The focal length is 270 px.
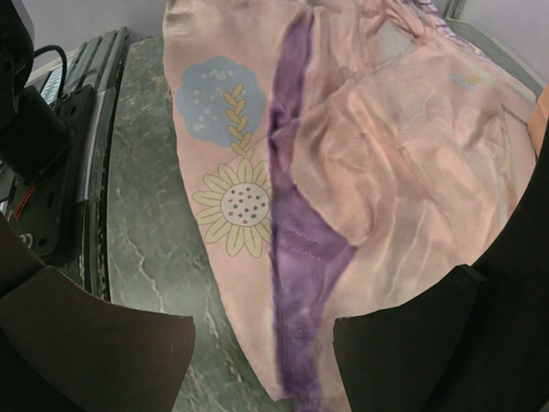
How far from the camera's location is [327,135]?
0.19 metres

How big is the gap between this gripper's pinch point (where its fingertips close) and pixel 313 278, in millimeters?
55

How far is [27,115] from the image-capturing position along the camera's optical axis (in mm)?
129

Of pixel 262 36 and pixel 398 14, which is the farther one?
pixel 398 14

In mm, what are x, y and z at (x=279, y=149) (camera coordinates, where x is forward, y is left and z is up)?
(185, -3, 39)

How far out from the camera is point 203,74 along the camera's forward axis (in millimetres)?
167

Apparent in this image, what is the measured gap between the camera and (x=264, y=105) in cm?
18.4

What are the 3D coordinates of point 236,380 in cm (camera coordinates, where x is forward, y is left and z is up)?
(12.6, 2.1, -9.6)

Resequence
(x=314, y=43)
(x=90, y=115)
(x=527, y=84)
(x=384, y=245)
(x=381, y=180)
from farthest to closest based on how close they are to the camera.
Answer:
1. (x=527, y=84)
2. (x=90, y=115)
3. (x=314, y=43)
4. (x=381, y=180)
5. (x=384, y=245)

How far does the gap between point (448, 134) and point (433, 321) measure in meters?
0.23

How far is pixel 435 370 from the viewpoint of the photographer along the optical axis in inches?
1.33

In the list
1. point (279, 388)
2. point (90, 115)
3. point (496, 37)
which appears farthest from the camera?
point (496, 37)

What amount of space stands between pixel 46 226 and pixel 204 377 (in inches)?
5.96

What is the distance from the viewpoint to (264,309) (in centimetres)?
13.8

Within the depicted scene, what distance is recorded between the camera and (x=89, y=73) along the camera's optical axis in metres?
0.27

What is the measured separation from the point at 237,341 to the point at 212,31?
0.21 meters

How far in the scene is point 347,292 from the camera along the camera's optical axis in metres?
0.14

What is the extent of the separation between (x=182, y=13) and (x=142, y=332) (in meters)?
0.20

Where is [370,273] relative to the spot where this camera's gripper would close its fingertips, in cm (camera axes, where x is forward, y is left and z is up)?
(4.8, -6.2, 0.5)

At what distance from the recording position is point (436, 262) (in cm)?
15.1

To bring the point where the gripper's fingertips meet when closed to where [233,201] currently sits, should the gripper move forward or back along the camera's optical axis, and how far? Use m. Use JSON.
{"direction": "forward", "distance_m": 0.064}

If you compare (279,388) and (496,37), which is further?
(496,37)

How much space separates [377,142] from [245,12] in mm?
144

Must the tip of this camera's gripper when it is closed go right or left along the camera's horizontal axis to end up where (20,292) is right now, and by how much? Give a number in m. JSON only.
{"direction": "left", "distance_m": 0.032}

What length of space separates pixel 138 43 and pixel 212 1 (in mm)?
222

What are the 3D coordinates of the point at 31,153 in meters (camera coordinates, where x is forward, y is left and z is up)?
(0.144, 0.186, 0.040)

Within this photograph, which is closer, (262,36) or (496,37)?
(262,36)
